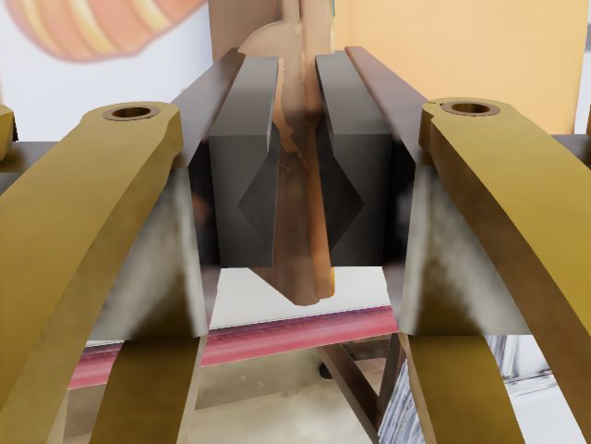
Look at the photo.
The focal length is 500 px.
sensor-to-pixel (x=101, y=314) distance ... 5.9 cm.
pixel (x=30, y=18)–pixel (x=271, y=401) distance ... 120.9 cm.
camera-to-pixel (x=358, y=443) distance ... 114.8 cm.
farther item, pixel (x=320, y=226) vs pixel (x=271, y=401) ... Pixel (x=271, y=401).
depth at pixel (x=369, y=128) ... 6.6 cm.
